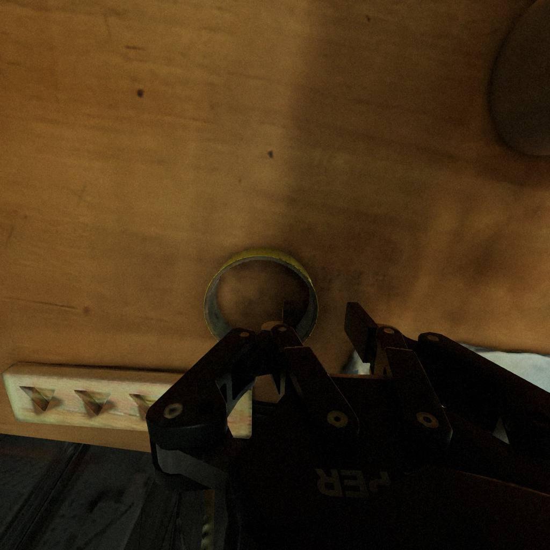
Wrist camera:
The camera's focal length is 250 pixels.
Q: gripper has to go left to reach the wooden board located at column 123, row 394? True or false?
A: True.
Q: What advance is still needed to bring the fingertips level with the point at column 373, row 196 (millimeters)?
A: Approximately 35 mm.
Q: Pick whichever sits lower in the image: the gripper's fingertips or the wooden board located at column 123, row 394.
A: The wooden board located at column 123, row 394.
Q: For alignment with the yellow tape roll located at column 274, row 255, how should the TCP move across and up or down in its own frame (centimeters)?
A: Left by 3.1 cm, up by 3.7 cm.
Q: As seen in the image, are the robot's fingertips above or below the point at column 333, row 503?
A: Above.
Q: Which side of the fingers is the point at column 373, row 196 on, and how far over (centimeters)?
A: Right by 4.1 cm.
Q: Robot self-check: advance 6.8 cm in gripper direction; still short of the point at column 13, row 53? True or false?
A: False.
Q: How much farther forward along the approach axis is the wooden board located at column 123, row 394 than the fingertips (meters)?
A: Approximately 0.015 m.
